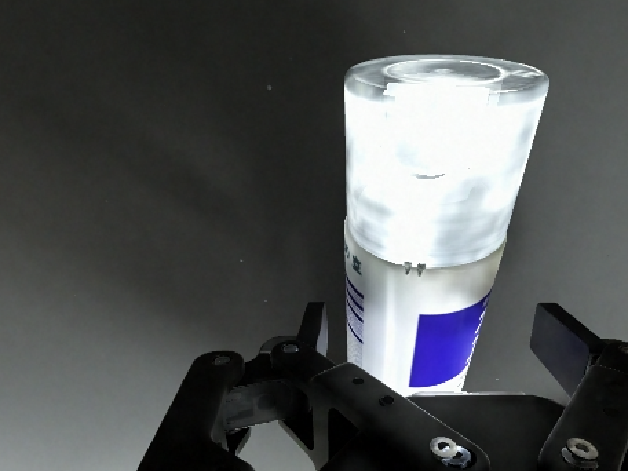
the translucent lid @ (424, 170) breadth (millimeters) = 53
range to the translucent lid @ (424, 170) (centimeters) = 11.3
